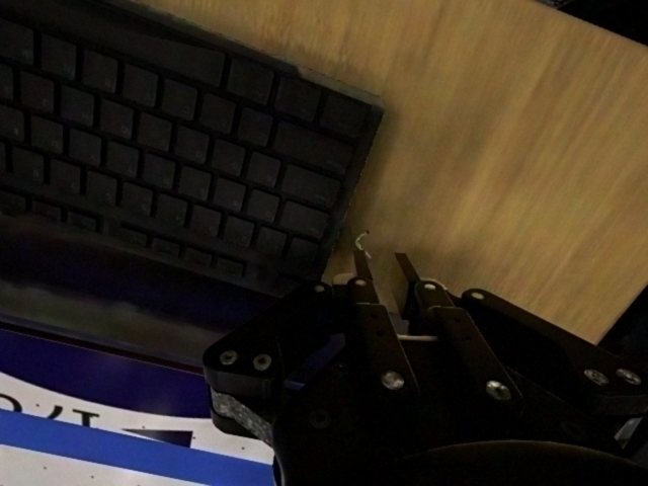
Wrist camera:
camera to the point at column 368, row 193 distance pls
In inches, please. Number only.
7.4
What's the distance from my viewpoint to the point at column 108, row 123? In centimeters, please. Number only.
14.6
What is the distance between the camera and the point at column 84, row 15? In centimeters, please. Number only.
13.1
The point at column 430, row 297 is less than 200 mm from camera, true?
yes
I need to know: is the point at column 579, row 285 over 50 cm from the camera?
no
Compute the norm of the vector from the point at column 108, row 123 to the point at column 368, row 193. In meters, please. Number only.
0.146
